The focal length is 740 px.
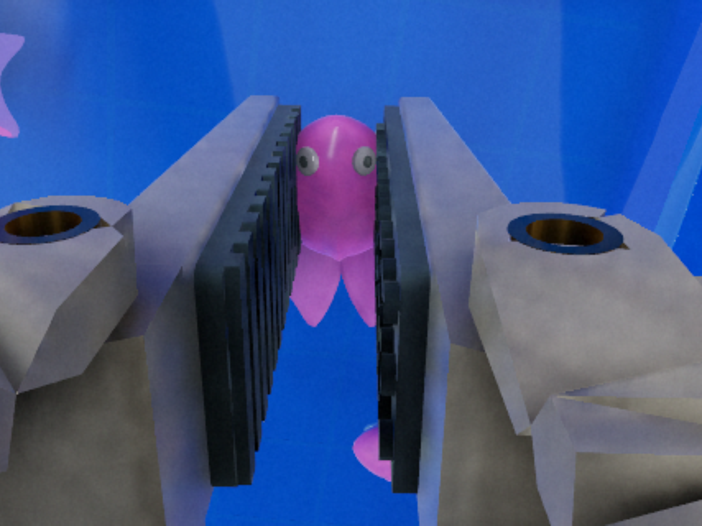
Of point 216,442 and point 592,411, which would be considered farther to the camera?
point 216,442

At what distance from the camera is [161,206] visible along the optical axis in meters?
0.059

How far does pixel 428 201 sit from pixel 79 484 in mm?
34

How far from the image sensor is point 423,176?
67 millimetres

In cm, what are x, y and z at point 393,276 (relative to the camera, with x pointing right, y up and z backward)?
(0.3, -0.1, -5.6)

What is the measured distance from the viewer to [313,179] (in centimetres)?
9.3

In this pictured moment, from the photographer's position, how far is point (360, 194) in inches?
3.72

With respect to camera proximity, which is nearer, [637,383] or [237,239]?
[637,383]

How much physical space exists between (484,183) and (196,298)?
2.8cm

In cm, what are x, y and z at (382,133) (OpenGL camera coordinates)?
(0.4, 1.6, -9.3)

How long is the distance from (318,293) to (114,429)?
77 mm

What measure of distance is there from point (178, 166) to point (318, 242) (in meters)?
0.035

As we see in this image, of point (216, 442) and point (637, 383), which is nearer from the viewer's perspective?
point (637, 383)

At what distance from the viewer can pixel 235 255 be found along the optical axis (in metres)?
0.052

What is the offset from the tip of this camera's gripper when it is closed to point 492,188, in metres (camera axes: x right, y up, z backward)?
(0.014, -0.005, 0.037)

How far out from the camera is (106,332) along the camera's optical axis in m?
0.037

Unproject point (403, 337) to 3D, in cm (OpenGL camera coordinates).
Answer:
(0.4, -0.5, -5.1)

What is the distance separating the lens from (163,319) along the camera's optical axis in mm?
43

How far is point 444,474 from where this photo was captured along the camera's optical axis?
1.63 inches

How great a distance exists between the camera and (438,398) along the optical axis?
4.4 centimetres

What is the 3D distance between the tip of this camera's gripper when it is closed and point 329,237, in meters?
0.009
